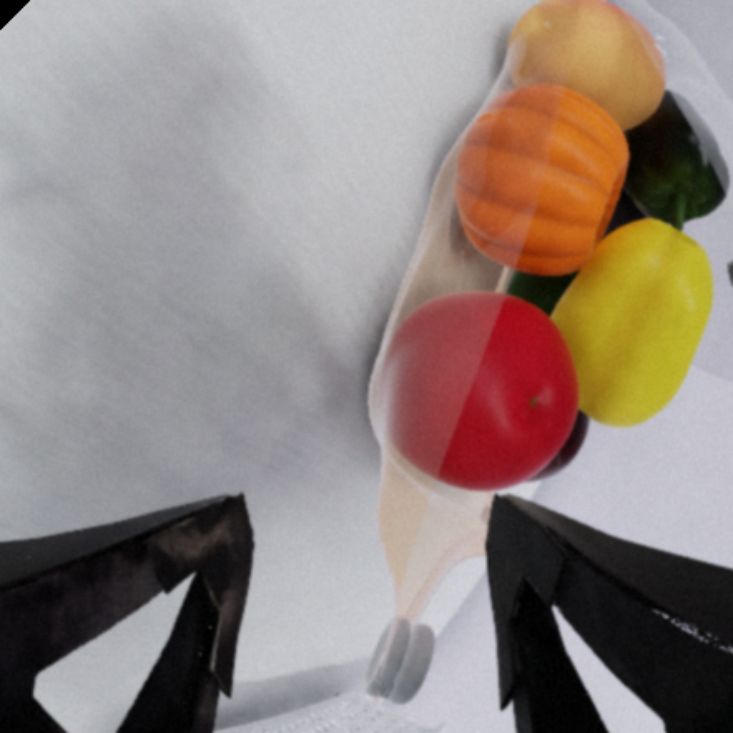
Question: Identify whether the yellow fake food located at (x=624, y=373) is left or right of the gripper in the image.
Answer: Right

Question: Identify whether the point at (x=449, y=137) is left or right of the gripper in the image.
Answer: Right

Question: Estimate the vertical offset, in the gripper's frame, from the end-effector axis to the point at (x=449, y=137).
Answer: Up: 11.2 cm

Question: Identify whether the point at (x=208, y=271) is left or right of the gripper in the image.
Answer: Left

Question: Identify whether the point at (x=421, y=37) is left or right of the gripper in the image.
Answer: Right

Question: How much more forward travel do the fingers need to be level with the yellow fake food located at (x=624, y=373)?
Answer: 6.2 cm

